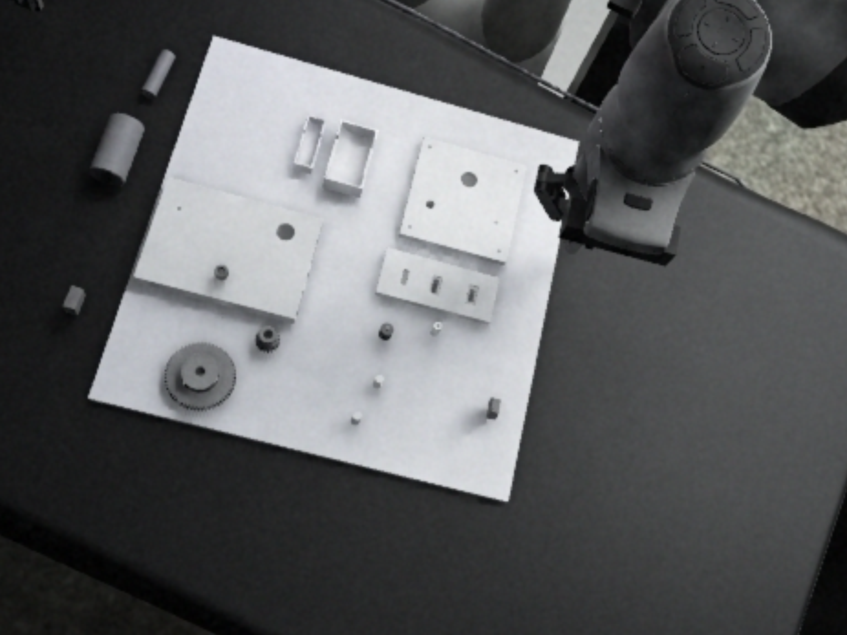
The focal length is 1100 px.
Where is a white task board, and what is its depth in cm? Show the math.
Pixel: (434, 187)
Edges: (150, 217), (544, 316)
Span in the image = sqrt((544 - 150)**2 + (316 - 217)**2) = 406 px
Actual span ~ 38.2 cm
Distance = focal length * actual span / span in the image = 1100 * 38.2 / 406 = 103.5 cm
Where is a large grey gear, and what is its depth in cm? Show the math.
Pixel: (207, 357)
Edges: (164, 376), (235, 376)
Span in the image = 235 - 164 = 71 px
Actual span ~ 6.2 cm
Distance = focal length * actual span / span in the image = 1100 * 6.2 / 71 = 96.1 cm
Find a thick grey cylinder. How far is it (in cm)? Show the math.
Pixel: (114, 154)
Edges: (104, 182), (129, 115)
Span in the image = sqrt((129 - 104)**2 + (182 - 115)**2) = 72 px
Actual span ~ 6.7 cm
Distance = focal length * actual span / span in the image = 1100 * 6.7 / 72 = 102.4 cm
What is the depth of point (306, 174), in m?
1.07
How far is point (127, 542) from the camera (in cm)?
93.4
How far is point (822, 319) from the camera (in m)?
1.14
